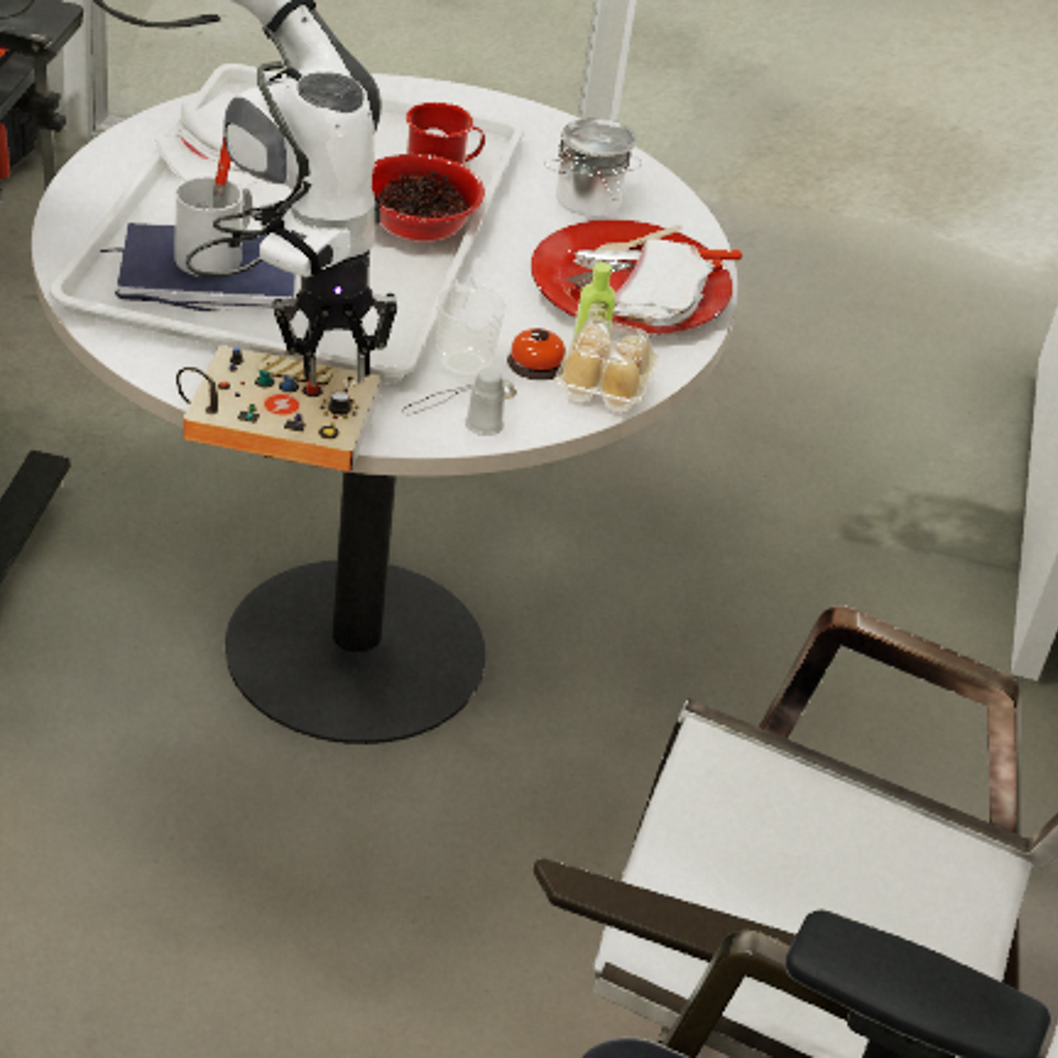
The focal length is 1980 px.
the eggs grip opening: 0.1 metres
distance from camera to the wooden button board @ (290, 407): 2.2 metres
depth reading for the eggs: 2.3 metres
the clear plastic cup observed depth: 2.3 metres
